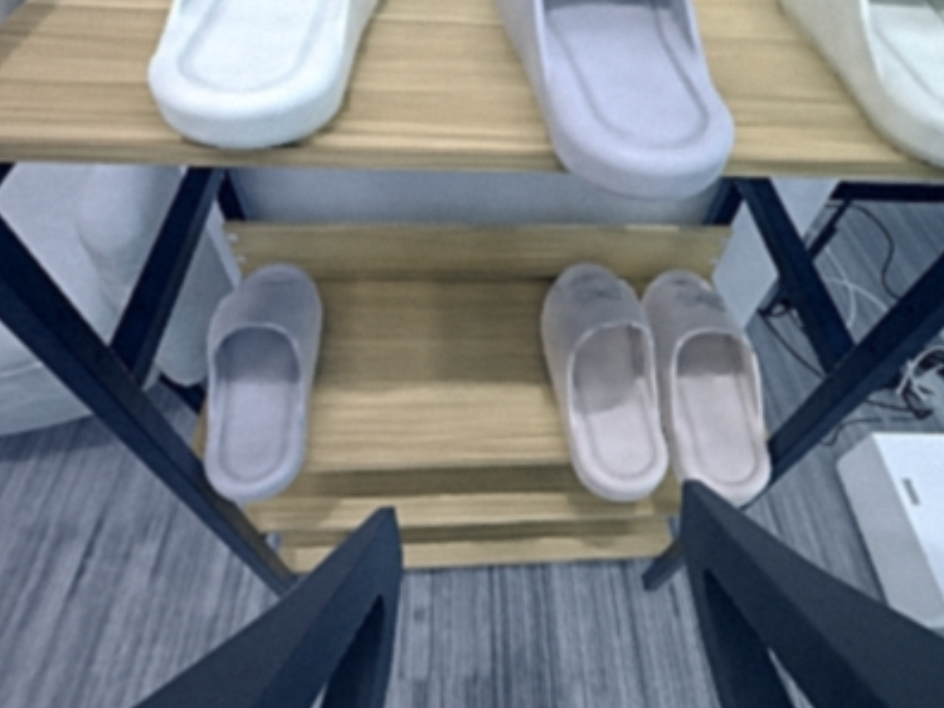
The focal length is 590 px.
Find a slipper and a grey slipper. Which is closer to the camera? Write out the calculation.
Slipper: pixel (601, 401), depth ≈ 60.2 cm
Grey slipper: pixel (604, 41), depth ≈ 32.5 cm
Comparison: 32.5 < 60.2
Answer: grey slipper
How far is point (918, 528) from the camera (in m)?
0.935
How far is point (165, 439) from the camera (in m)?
0.472
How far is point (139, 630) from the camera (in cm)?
88.1
